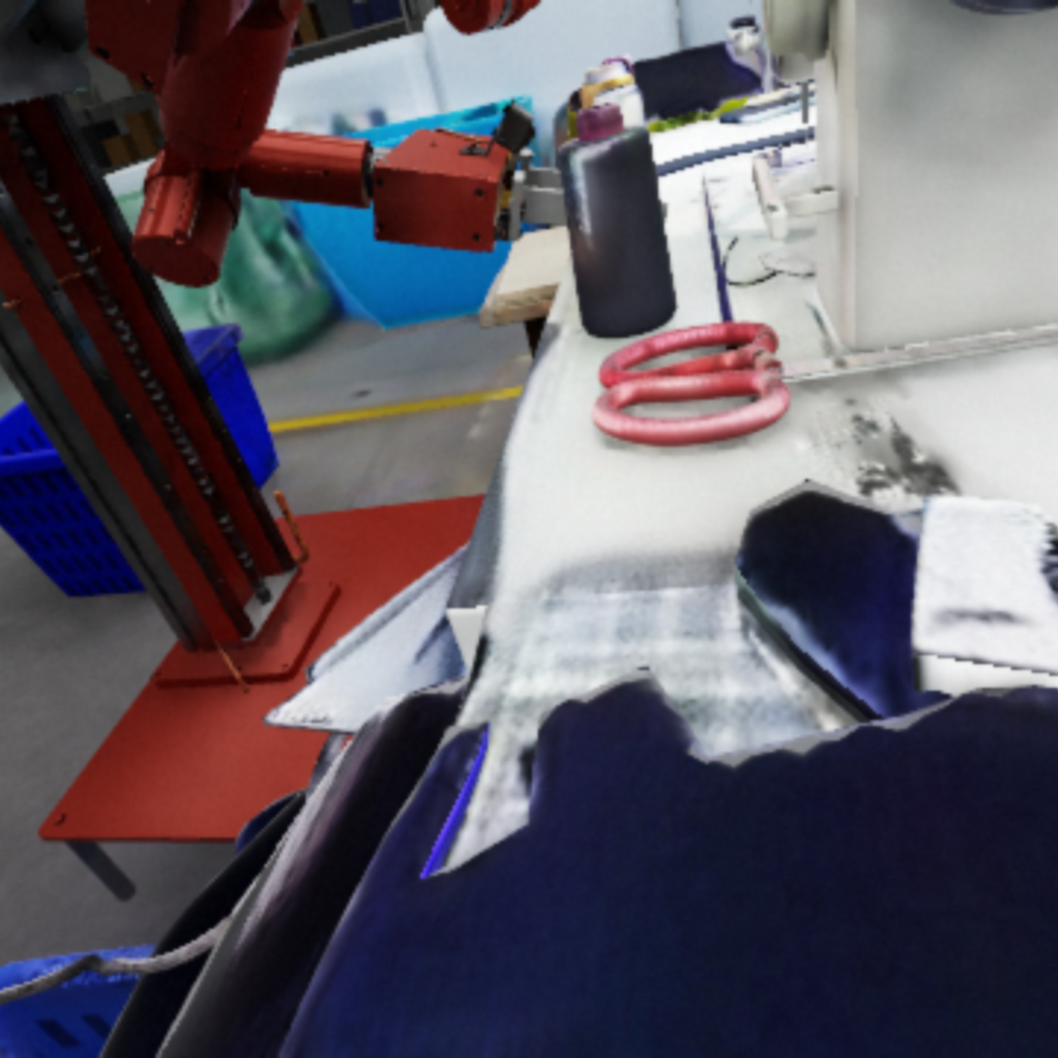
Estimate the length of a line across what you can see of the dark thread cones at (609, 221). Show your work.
Physical size ≈ 4.9 cm
Edges: (567, 228), (663, 213)
Apparent size = √((663 − 567)² + (228 − 213)²) = 97 px
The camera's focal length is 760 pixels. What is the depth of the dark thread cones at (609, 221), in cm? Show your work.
Distance from the camera = focal length × physical size ÷ apparent size = 760 × 4.9 ÷ 97 = 38.4 cm
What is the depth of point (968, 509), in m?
0.203
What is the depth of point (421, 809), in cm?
17.4
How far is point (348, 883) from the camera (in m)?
0.211
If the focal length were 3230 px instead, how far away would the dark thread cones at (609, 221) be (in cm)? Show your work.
Distance from the camera = focal length × physical size ÷ apparent size = 3230 × 4.9 ÷ 97 = 163.2 cm
